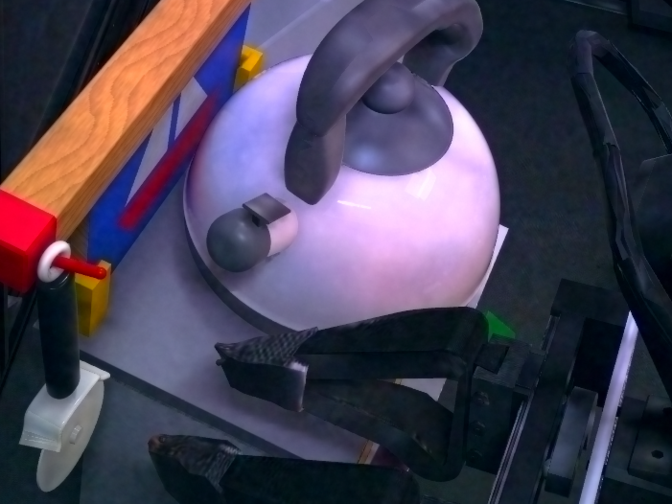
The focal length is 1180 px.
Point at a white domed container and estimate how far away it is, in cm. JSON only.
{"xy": [297, 202], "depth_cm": 41.0}
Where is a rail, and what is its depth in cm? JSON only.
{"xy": [21, 205], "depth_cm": 33.6}
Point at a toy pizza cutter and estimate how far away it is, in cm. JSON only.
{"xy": [57, 412], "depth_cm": 37.8}
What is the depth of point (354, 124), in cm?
41.3
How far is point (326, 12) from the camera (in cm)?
66.1
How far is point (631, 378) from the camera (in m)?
0.650
